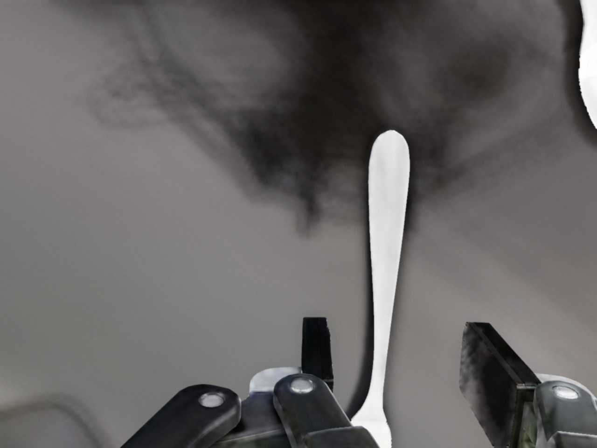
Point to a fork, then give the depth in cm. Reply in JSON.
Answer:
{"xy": [385, 193], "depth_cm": 20.1}

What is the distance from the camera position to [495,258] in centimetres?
21.6

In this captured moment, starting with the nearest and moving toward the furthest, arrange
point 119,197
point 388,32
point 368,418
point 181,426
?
point 181,426 < point 388,32 < point 119,197 < point 368,418

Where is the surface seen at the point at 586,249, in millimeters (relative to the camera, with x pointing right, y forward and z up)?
(109, 214, -10)

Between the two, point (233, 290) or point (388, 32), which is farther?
point (233, 290)

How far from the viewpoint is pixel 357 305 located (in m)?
0.22

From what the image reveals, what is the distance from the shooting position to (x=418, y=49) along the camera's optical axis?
188 mm

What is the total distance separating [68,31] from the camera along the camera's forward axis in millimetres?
185

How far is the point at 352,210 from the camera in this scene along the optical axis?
20.8 centimetres

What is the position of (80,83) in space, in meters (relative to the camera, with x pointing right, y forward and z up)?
(-0.074, 0.192, 0.048)

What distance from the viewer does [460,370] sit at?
0.17 m

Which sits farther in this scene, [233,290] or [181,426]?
[233,290]

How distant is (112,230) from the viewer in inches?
8.33

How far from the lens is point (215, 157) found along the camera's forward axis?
20.1 centimetres

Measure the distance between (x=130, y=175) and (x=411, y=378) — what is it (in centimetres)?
13.9

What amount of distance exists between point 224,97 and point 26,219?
0.287 ft

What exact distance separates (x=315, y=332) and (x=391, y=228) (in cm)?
6.5

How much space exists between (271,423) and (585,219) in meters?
0.15
